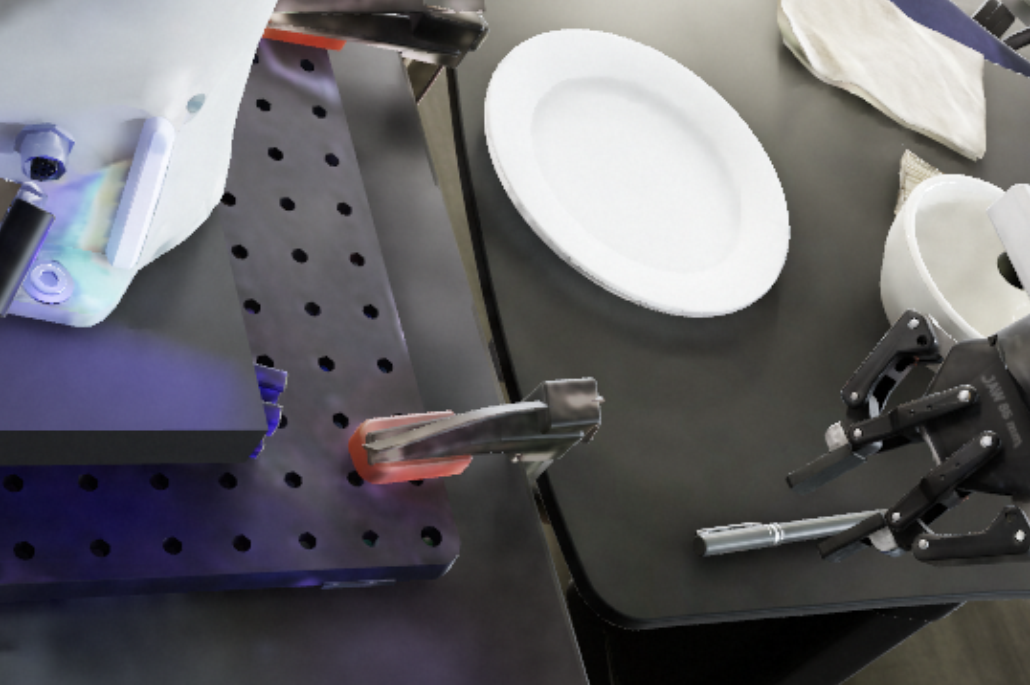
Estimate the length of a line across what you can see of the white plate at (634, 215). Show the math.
Actual size ≈ 19.2 cm
Edge pixels: (513, 49), (759, 296)
Size in pixels = √((759 − 513)² + (296 − 49)²) = 349 px
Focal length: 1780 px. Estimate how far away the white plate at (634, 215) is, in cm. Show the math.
Distance from the camera = focal length × actual size ÷ size in pixels = 1780 × 19.2 ÷ 349 = 97.9 cm
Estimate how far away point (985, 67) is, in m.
1.257
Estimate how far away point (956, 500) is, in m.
0.875
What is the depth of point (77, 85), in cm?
53.9
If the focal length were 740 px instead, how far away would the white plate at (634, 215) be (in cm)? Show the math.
Distance from the camera = focal length × actual size ÷ size in pixels = 740 × 19.2 ÷ 349 = 40.7 cm
